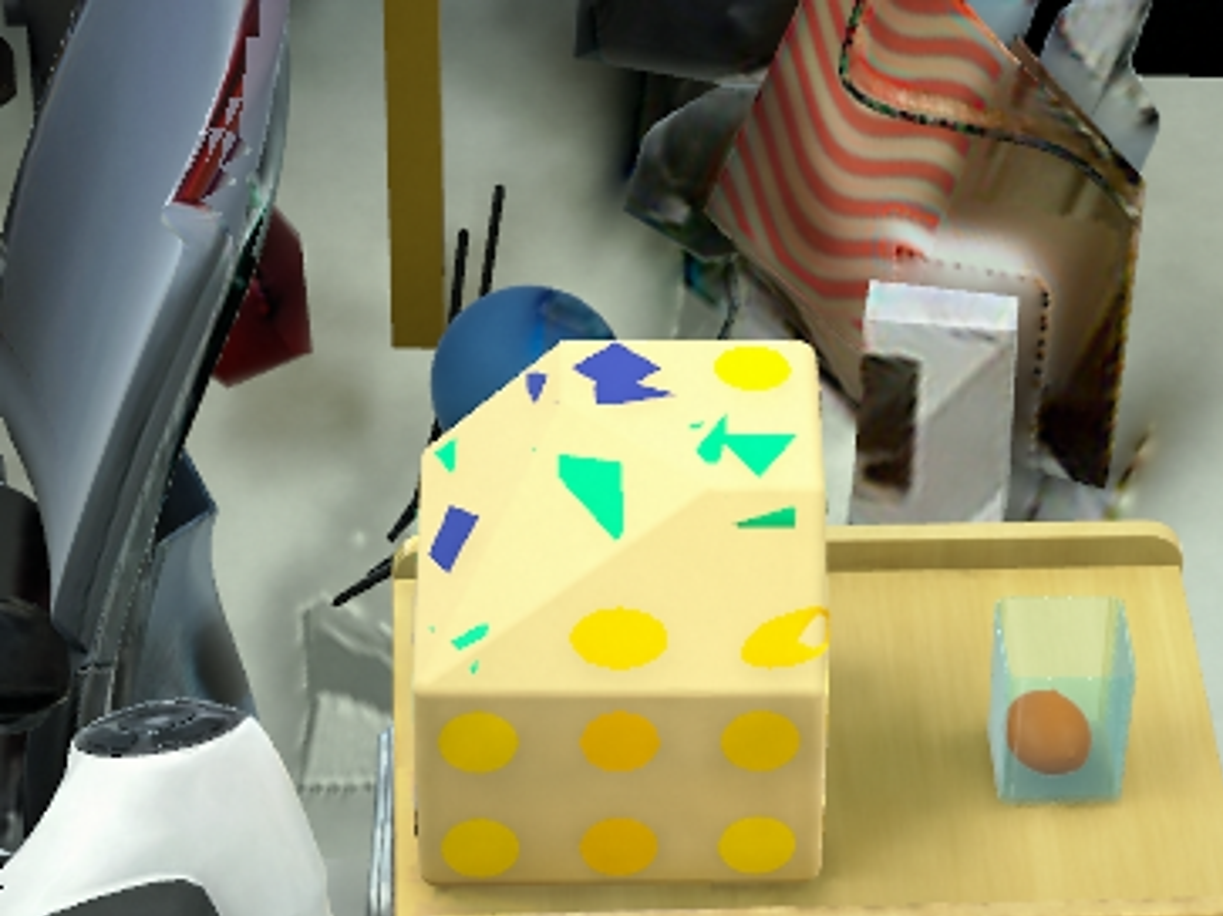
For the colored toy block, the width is 0.18 meters.
